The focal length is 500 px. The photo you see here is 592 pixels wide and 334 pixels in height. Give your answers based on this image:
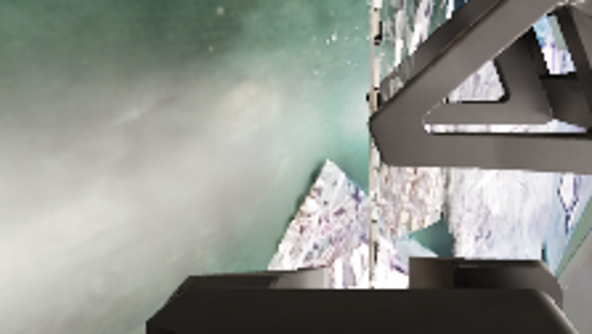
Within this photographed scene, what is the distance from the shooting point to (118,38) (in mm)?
243

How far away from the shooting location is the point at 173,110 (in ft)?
0.87

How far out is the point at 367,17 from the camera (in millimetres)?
350

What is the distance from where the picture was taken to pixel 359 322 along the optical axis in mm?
86

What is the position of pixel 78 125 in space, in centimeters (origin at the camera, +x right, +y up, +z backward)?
(-9.4, 2.1, -23.9)

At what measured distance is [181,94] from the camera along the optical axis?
10.54 inches

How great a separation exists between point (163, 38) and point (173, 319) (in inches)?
7.67

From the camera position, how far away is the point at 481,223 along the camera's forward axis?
0.42 metres

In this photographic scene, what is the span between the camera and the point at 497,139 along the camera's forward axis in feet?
0.41

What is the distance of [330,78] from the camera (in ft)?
1.10

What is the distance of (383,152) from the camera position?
5.39 inches

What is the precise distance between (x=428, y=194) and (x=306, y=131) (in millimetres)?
149

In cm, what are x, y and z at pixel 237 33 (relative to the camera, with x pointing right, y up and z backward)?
(-3.1, 7.8, -28.3)

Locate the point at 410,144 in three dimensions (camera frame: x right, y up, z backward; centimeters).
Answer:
(3.3, 0.7, -13.4)
